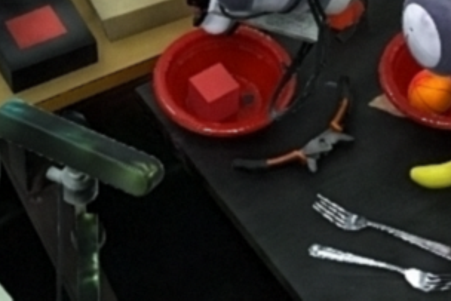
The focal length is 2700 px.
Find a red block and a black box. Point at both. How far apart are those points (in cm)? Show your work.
Red block: at (206, 97), depth: about 333.8 cm
Black box: at (49, 31), depth: about 335.5 cm
Difference in the image plane: about 21.3 cm
Depth difference = 335.5 - 333.8 = 1.7 cm
Distance = sqrt(difference in the image plane^2 + depth difference^2) = sqrt(21.3^2 + 1.7^2) = 21.4 cm
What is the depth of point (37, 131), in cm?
255.3
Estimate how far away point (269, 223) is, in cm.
328.0
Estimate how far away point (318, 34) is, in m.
3.050
